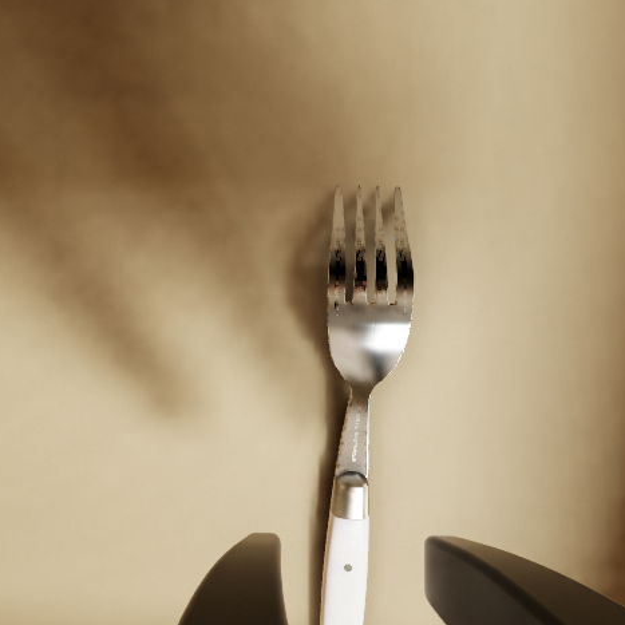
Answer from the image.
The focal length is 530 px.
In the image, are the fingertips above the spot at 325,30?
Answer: no
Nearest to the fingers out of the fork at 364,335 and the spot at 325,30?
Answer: fork
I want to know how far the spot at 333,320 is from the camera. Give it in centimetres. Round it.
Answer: 16
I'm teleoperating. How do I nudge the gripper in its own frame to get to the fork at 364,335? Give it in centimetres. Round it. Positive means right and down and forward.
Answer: [+1, -6, +1]
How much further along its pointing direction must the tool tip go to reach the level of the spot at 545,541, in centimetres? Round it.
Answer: 5
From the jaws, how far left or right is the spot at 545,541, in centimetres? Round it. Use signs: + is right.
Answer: +8
